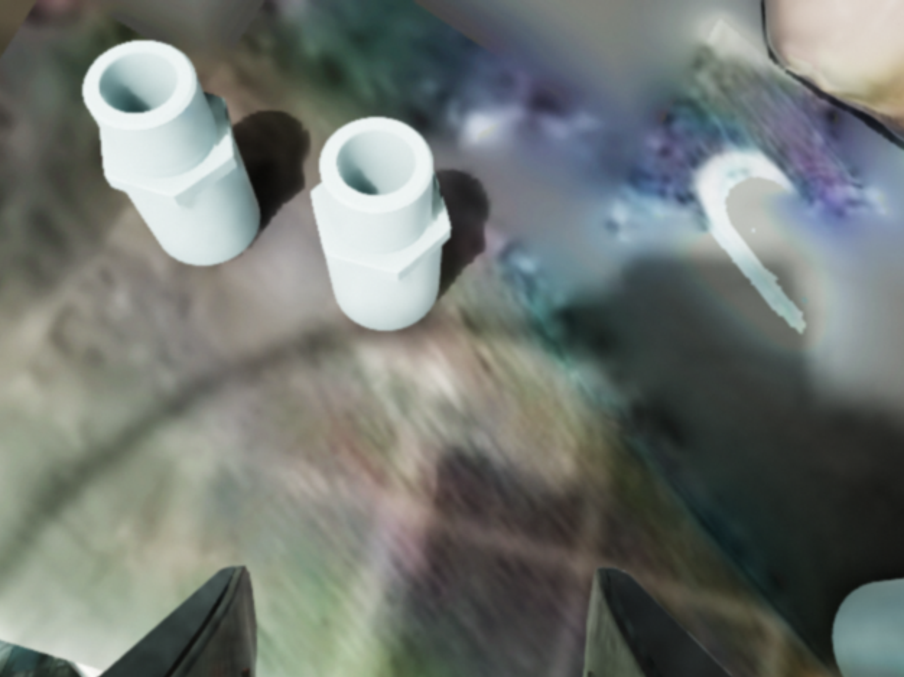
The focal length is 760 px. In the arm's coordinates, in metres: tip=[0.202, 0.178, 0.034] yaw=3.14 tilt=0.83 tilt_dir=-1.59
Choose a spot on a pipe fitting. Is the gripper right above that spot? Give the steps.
Pipe fitting: at (204, 198)
Spot straight below the gripper: (416, 625)
Gap right in the picture: about -0.055 m
Gap up in the picture: about 0.102 m
Picture right, in the arm's axes = (cos(yaw), sin(yaw)) = (cos(3.14), sin(3.14)) = (-1.000, 0.002)
Picture up, in the arm's axes = (-sin(yaw), cos(yaw)) = (-0.002, -1.000)
Move = gap right * picture right + gap up * picture up = -0.055 * (-1.000, 0.002) + 0.102 * (-0.002, -1.000) = (0.055, -0.102) m
Target = tip + move = (0.202, 0.178) + (0.055, -0.102) = (0.257, 0.076) m
Length of the move = sqrt(0.055^2 + (-0.102)^2) = 0.116 m
Lined up (within 0.02 m)? 0.116 >= 0.02, so no
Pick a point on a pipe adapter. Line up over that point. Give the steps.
Pipe adapter: at (374, 179)
Spot straight below the gripper: (416, 625)
Gap right in the picture: about -0.011 m
Gap up in the picture: about 0.103 m
Picture right, in the arm's axes = (cos(yaw), sin(yaw)) = (cos(3.14), sin(3.14)) = (-1.000, 0.002)
Picture up, in the arm's axes = (-sin(yaw), cos(yaw)) = (-0.002, -1.000)
Move = gap right * picture right + gap up * picture up = -0.011 * (-1.000, 0.002) + 0.103 * (-0.002, -1.000) = (0.011, -0.103) m
Target = tip + move = (0.202, 0.178) + (0.011, -0.103) = (0.213, 0.075) m
Length of the move = sqrt(0.011^2 + (-0.103)^2) = 0.104 m
Lined up before the move (within 0.02 m)? 0.104 >= 0.02, so no
